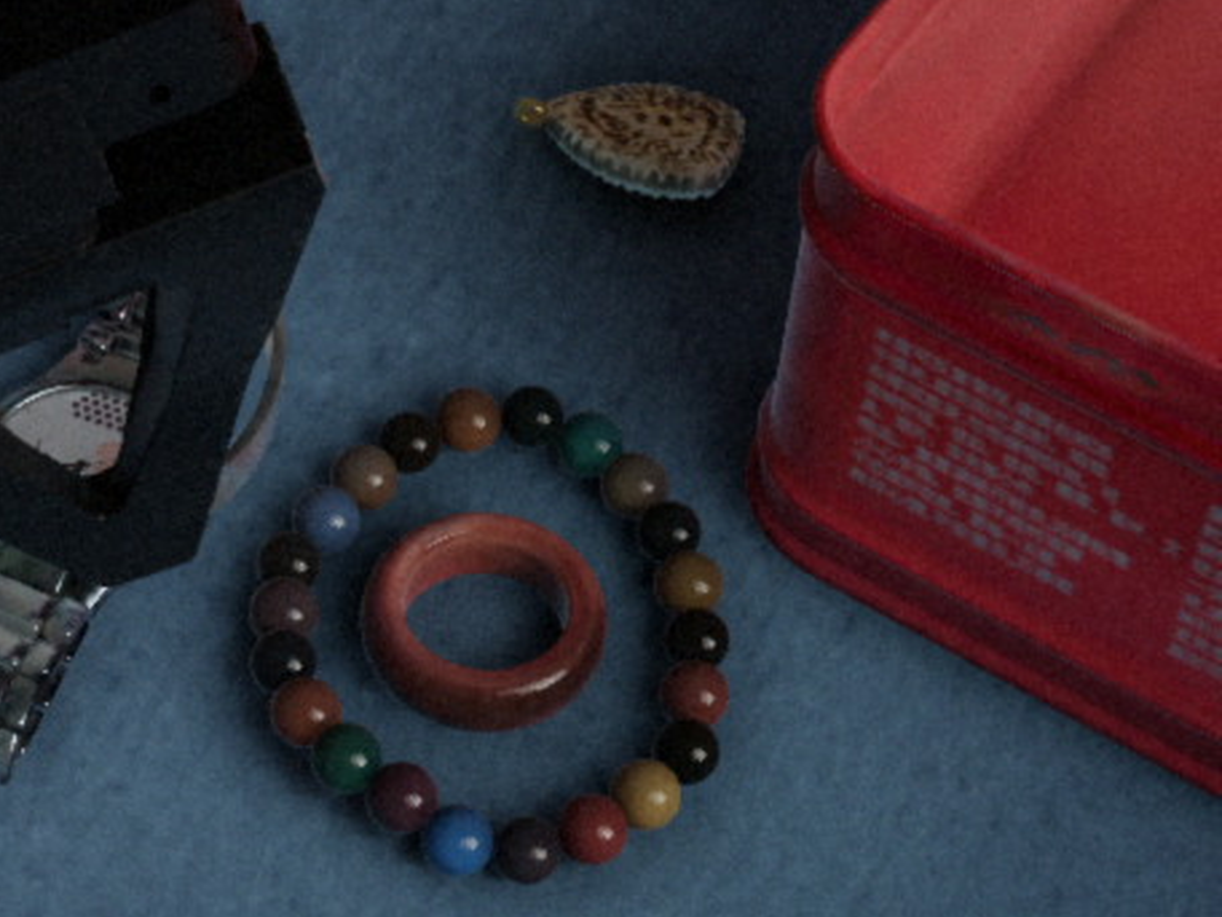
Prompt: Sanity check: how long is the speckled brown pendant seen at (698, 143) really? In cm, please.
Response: 3 cm

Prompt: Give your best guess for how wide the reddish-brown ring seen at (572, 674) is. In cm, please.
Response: 3 cm

